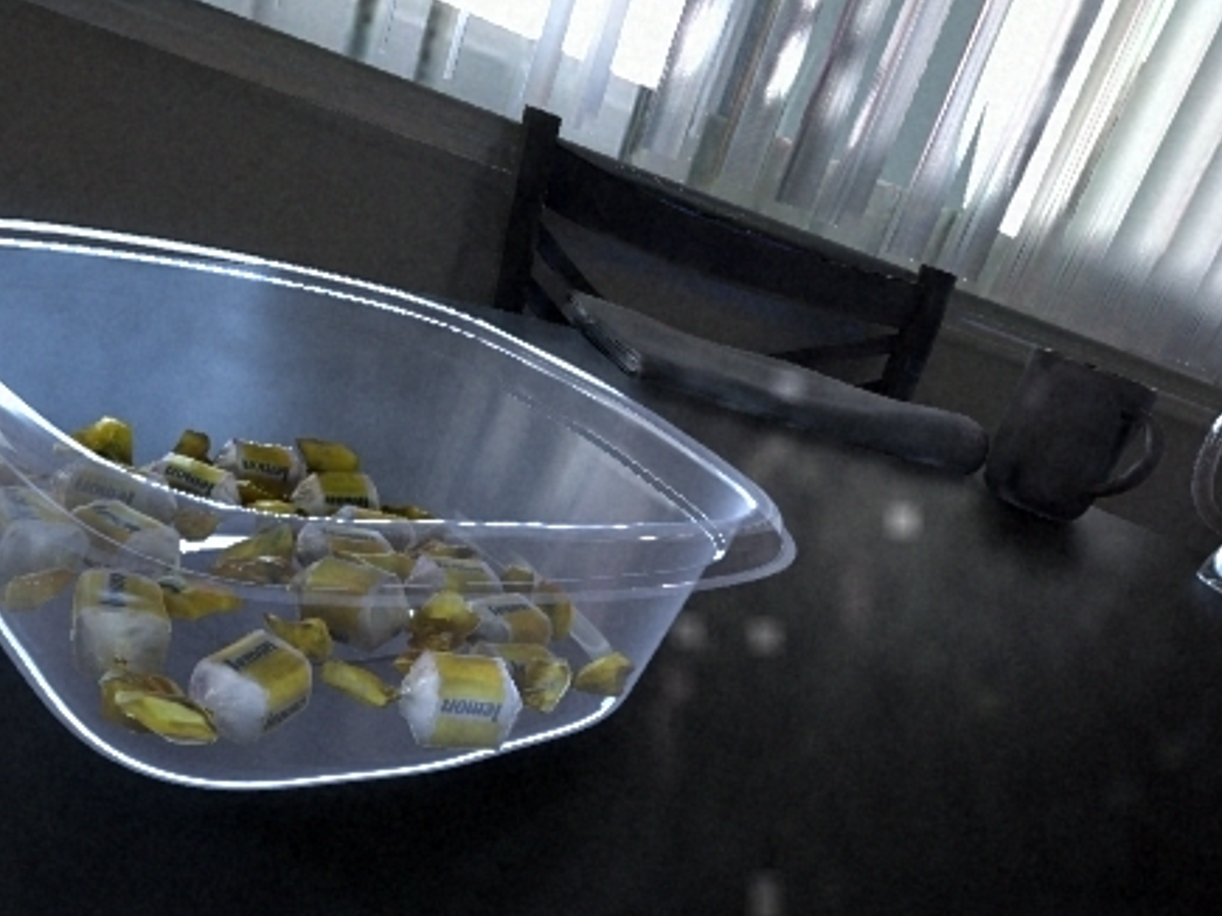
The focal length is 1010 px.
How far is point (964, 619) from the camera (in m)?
0.411
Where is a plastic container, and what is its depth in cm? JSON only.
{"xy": [122, 627], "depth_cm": 14.4}
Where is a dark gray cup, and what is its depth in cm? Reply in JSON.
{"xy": [1088, 434], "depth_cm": 69.1}
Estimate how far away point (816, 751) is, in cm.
25.4
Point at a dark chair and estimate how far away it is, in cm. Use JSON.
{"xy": [633, 212], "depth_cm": 89.1}
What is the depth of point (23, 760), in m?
0.157
